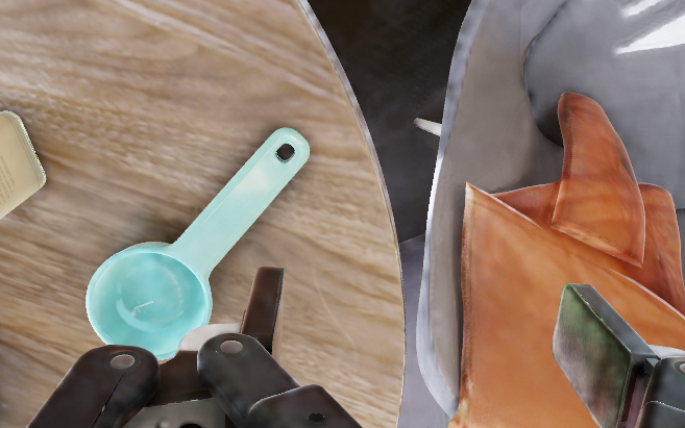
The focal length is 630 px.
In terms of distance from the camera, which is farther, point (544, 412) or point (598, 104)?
point (598, 104)

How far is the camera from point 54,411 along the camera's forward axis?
95mm

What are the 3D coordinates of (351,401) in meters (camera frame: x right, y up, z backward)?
(0.006, -0.113, -0.383)

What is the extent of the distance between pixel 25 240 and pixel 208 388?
281 millimetres

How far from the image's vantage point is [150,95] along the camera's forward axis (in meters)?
0.31

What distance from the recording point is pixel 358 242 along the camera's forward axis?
13.36 inches

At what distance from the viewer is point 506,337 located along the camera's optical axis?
717 millimetres

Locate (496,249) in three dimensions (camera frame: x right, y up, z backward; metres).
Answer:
(0.186, -0.043, -0.769)

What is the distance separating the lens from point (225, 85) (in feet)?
1.01

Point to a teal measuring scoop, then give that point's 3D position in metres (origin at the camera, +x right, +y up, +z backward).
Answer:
[172, 298], at (-0.095, -0.047, -0.353)

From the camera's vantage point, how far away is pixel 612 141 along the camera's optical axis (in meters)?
0.90

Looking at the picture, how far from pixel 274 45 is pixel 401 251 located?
1133 mm

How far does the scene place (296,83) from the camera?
1.004ft

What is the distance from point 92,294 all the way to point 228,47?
0.14 meters

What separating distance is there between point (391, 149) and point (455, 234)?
61.4cm

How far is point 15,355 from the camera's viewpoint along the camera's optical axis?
1.246 feet

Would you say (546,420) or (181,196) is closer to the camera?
(181,196)

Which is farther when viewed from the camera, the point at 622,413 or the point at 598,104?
the point at 598,104
